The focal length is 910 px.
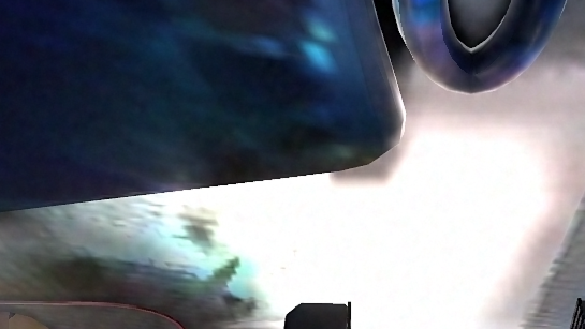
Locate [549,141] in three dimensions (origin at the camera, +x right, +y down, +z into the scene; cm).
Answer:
(3.7, -0.3, 13.0)

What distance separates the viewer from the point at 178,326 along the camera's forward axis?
21.1cm

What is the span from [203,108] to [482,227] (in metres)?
0.07

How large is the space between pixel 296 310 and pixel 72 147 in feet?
0.12

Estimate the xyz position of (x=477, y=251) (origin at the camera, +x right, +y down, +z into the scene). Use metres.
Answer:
(0.034, 0.016, 0.166)

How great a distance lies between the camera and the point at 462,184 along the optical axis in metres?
0.14

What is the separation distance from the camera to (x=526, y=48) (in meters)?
0.10

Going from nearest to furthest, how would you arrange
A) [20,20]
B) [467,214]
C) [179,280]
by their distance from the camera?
[20,20] < [467,214] < [179,280]

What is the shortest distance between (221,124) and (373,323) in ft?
0.36

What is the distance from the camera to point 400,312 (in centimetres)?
19.7

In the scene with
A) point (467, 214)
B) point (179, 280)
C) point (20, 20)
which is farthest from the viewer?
point (179, 280)

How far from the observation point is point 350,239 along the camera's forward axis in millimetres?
164

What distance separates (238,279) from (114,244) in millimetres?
26

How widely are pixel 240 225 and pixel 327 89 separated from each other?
0.07 metres

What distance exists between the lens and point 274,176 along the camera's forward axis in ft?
0.38

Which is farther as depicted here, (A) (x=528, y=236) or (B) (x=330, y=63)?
(A) (x=528, y=236)

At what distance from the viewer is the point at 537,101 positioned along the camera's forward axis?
0.396 feet

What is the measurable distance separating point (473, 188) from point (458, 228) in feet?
0.05

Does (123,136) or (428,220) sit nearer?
(123,136)

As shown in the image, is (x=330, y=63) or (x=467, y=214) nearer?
(x=330, y=63)

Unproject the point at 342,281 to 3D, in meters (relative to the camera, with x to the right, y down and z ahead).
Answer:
(0.010, 0.024, 0.183)

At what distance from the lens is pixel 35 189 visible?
0.12m

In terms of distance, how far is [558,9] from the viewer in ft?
0.31
